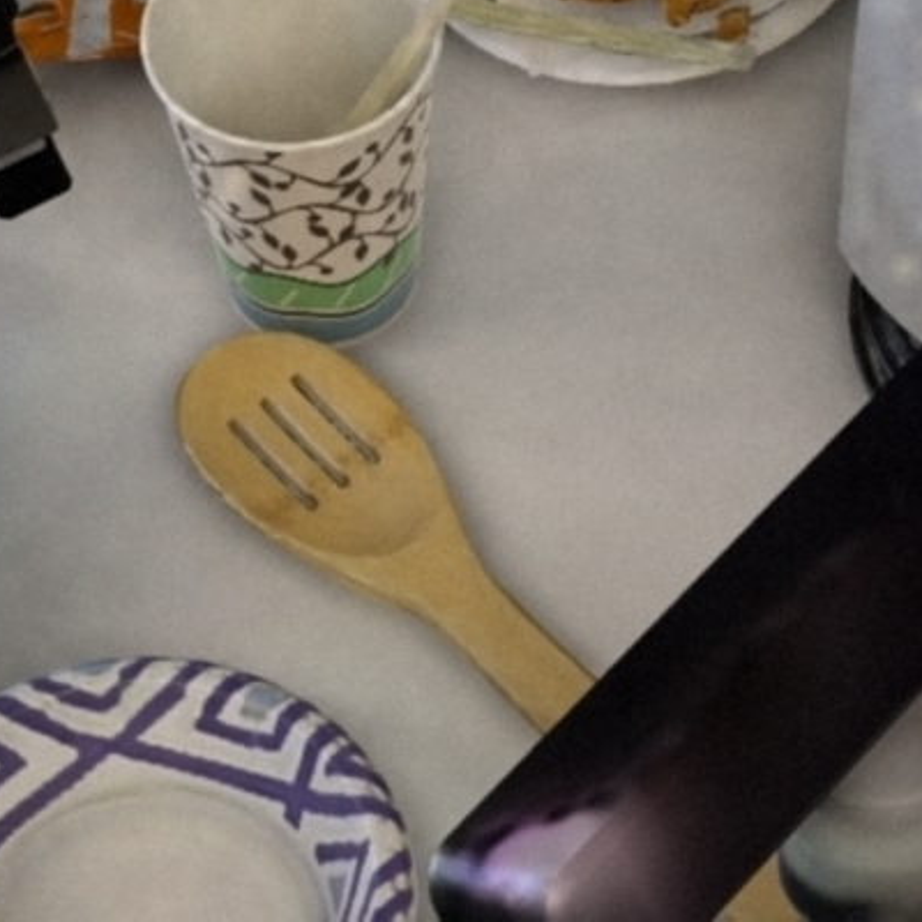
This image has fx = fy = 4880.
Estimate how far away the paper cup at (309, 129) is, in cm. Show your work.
Real size ≈ 7.7 cm
Edges: (168, 115), (428, 142)
Apparent size = sqrt((428 - 168)^2 + (142 - 115)^2) = 261 px
Distance from the camera = focal length * real size / apparent size = 4880 * 7.7 / 261 = 144.0 cm
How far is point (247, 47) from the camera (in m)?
1.46
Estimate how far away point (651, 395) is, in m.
1.45
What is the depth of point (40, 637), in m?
1.41
